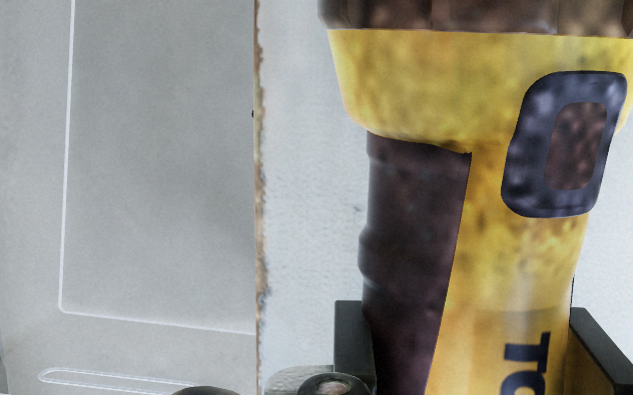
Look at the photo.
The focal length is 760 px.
Measured in 3D, the distance from pixel (x=534, y=274) to pixel (x=289, y=215) is 0.085 m.
The segment joining pixel (x=272, y=257) and pixel (x=548, y=193) has a length of 0.097 m.
Between pixel (x=465, y=226) and pixel (x=267, y=256), the one that lies farther from the camera is pixel (x=267, y=256).
